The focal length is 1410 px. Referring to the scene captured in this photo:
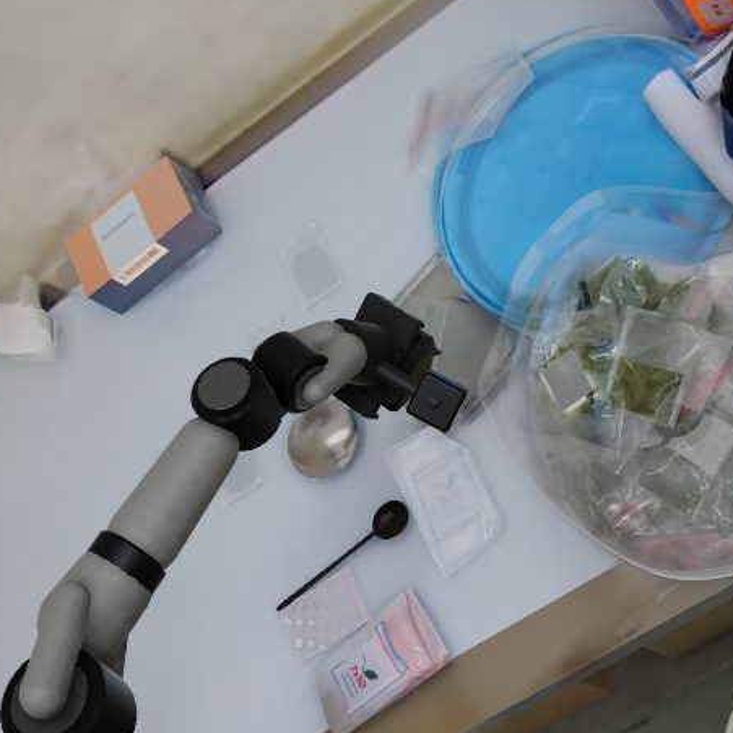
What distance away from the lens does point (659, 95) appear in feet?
4.665

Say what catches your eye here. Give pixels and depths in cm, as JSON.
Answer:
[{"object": "translucent plastic pouch", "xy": [457, 520], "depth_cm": 144.3}, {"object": "orange-brown grey carton", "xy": [147, 231], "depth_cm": 170.6}]

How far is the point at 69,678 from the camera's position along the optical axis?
1054mm

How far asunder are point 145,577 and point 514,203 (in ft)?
1.989

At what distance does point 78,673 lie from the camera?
106.0cm

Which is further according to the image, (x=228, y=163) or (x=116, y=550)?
(x=228, y=163)

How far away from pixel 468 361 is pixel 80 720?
61.5cm

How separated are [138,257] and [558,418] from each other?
0.660 metres

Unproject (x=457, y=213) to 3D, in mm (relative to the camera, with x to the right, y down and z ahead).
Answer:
(98, -165, 1531)

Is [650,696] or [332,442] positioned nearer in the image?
[332,442]

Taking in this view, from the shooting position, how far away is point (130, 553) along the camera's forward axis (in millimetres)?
1112

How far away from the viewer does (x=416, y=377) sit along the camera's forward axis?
137.1 centimetres

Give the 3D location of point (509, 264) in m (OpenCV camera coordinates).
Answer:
(0.149, -0.106, 1.474)

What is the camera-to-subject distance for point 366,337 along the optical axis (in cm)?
125.0

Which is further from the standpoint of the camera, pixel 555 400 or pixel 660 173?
pixel 660 173

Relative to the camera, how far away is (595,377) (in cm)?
123.1

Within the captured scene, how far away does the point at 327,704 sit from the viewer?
143.6 centimetres

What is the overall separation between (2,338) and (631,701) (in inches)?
39.25
